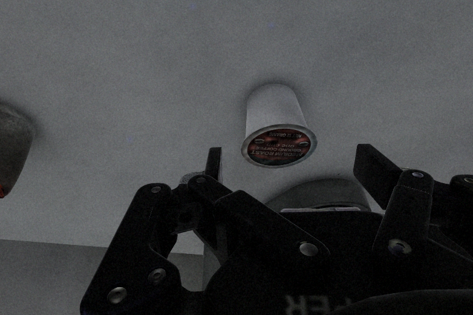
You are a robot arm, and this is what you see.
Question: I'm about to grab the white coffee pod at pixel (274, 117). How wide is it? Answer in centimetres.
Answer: 4.5

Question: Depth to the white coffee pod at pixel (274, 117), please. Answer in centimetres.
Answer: 16.1

